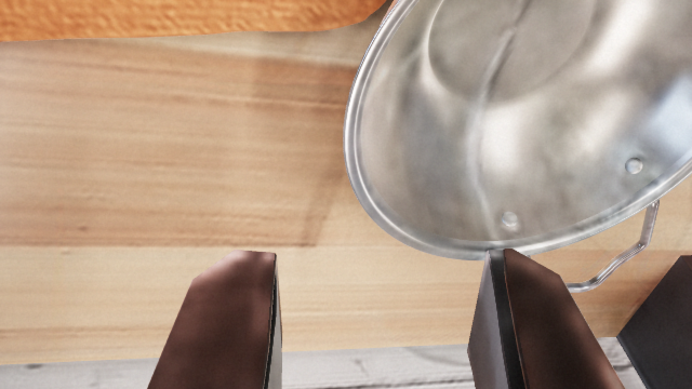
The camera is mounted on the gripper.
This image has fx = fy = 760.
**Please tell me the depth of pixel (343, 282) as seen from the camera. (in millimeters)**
It's about 225 millimeters away.

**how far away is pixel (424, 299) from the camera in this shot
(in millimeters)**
Its depth is about 242 millimeters.

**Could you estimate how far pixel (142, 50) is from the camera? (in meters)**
Pixel (142, 50) sits about 0.155 meters away.

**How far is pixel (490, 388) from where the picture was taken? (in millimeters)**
107 millimeters or so.

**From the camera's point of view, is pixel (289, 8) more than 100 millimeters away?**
Yes.

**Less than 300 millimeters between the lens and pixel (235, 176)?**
Yes.

